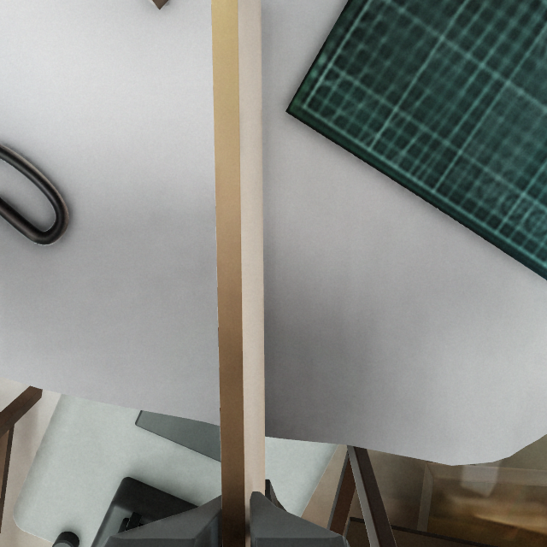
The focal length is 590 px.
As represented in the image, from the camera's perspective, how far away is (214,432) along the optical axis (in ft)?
3.229

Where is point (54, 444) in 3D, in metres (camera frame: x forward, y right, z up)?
(0.999, -0.371, -0.290)

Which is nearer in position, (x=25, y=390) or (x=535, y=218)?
(x=535, y=218)

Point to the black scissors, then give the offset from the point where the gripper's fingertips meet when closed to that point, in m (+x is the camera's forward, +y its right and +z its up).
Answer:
(14, 157), offset (0.184, -0.156, 0.152)

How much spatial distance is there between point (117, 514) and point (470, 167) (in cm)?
79.8

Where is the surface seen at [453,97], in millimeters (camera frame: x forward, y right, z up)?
(372, 114, 111)

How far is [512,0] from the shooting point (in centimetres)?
36.1

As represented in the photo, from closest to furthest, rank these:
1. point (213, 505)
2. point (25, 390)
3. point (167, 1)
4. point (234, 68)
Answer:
point (234, 68) < point (213, 505) < point (167, 1) < point (25, 390)

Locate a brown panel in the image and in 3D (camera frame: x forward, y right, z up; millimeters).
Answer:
[234,401], at (145, -10, -31)

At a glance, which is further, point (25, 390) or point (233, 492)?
point (25, 390)

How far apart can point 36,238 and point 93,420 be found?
2.214ft

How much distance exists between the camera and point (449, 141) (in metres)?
0.378

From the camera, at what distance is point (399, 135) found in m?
0.377

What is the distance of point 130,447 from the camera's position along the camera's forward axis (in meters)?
0.998

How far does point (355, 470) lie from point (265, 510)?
2.833 feet

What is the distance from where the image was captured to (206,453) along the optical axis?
99.1 cm

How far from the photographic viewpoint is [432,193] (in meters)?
0.384

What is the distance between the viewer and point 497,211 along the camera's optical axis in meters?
0.386

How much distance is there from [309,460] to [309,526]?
0.907 metres
